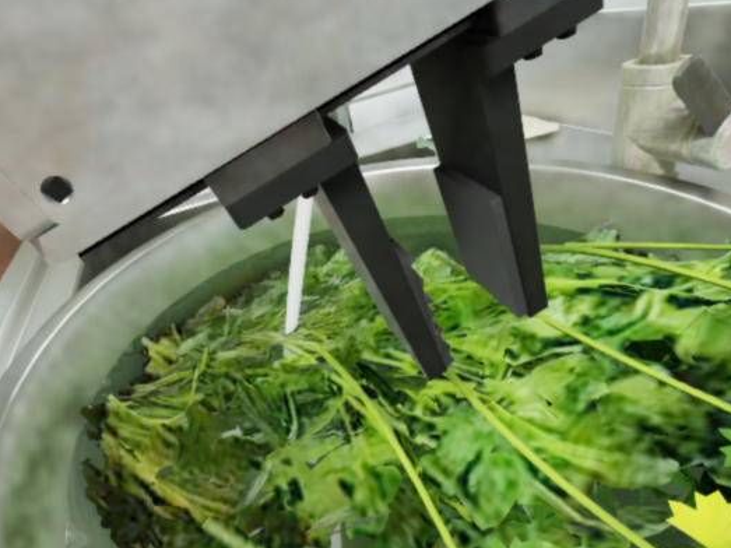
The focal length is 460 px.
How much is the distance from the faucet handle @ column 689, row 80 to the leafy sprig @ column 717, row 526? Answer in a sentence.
The distance is about 25.2cm.
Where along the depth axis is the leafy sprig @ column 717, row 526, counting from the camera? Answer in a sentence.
I'd say 12.4cm.
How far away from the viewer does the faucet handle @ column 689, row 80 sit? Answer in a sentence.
I'd estimate 28.2cm.
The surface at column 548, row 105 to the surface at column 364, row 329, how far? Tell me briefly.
Approximately 36.9cm.
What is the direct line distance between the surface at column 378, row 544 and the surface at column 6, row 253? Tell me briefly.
approx 58.4cm
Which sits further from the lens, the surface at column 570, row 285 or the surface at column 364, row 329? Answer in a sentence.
The surface at column 364, row 329 is further away.
